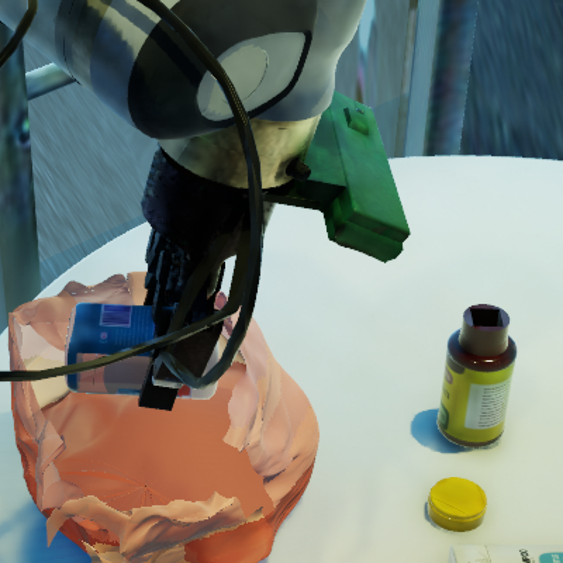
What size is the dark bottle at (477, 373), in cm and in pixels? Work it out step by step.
Real size: about 10.9 cm
Edges: (465, 447), (489, 304)
Size in the image = sqrt((489 - 465)^2 + (447 - 304)^2) = 145 px
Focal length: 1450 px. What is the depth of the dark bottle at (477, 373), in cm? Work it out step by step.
Distance = focal length * real size / size in the image = 1450 * 10.9 / 145 = 109.0 cm
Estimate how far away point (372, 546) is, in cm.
100.2
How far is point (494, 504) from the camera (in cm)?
103.2
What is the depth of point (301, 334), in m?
1.198
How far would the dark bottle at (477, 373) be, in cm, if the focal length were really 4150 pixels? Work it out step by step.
Distance = focal length * real size / size in the image = 4150 * 10.9 / 145 = 312.0 cm
